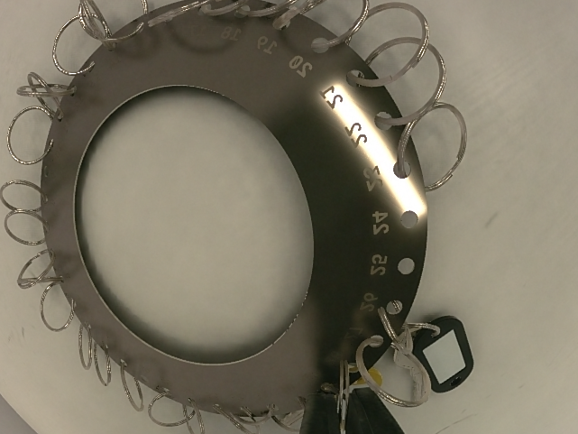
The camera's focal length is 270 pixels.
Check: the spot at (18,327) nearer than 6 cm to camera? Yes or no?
No.
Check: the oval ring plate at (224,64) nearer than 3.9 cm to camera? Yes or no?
No.
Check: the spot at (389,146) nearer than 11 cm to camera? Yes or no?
Yes.
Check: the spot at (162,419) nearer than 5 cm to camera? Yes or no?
No.
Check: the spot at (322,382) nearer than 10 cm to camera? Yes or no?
Yes.
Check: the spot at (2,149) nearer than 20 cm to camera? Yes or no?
Yes.
